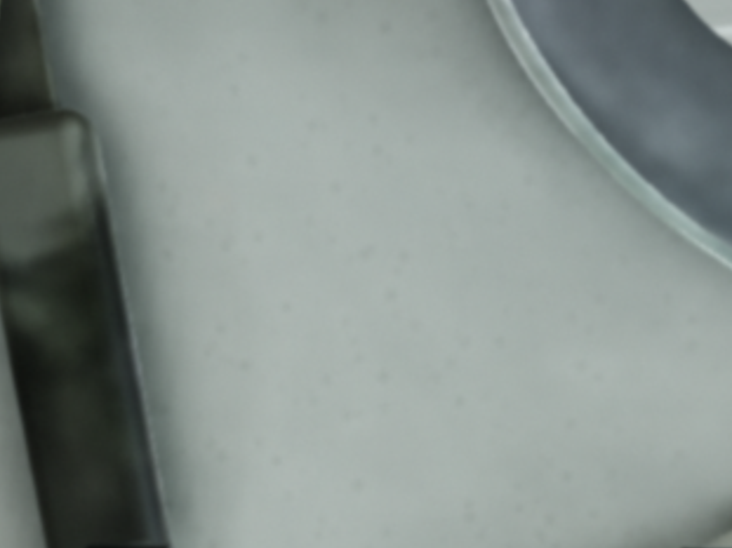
What's the depth of the spot at pixel <443, 492> in this frame? Give it in inches.
Answer: 8.2 inches
Along the viewing direction, how far away is the spot at pixel <683, 8>? Give it in inches.
Answer: 7.6 inches
What's the z-distance of the spot at pixel <608, 229> from the camera? Give it in inches.
Answer: 7.9 inches
If you measured straight from the spot at pixel <728, 332> to the spot at pixel <198, 403> with a ruler, what would you get? Give it in inches.
Answer: 4.3 inches
Tell me the distance between the spot at pixel <443, 492> and the spot at pixel <438, 15>. Give it in inches.
Answer: 3.8 inches
Depth estimate for the spot at pixel <438, 15>, please. Give it in inches.
Answer: 7.7 inches
Work out how far the spot at pixel <198, 403> is from the camera's viewpoint. Give it in inches.
Answer: 8.1 inches
